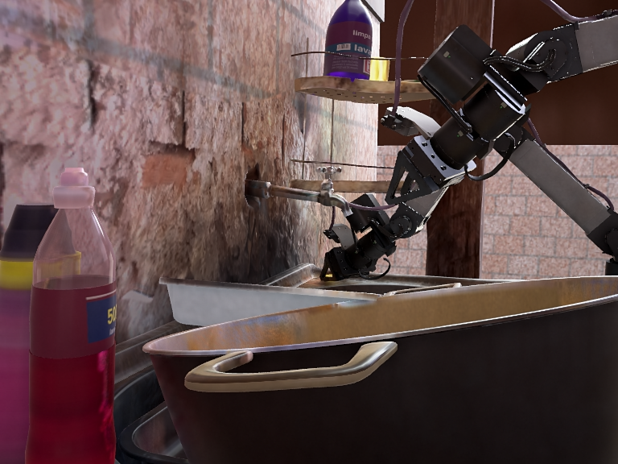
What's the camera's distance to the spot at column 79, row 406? 435 mm
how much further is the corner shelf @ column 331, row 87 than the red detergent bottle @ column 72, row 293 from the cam 819 mm
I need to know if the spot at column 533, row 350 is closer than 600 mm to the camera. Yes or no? yes
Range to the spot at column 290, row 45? 1270 mm
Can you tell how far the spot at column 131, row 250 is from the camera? 763 mm
